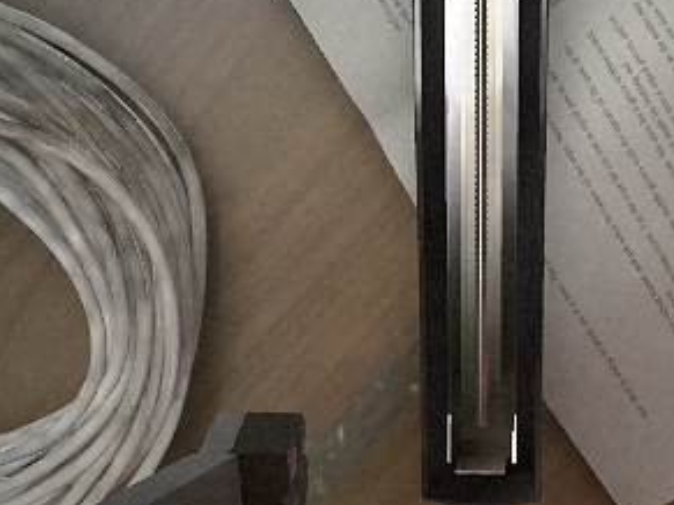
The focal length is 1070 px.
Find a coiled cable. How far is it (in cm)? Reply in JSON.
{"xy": [140, 339], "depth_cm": 29.1}
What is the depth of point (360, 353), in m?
0.336
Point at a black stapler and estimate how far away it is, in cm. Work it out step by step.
Position in the image: (482, 72)
Edge pixels: (416, 209), (544, 209)
Size in pixels = 544 - 416 = 128 px
Physical size ~ 3.2 cm
Depth = focal length * physical size / size in pixels = 1070 * 3.2 / 128 = 26.8 cm
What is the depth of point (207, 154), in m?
0.320
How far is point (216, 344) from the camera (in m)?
0.335
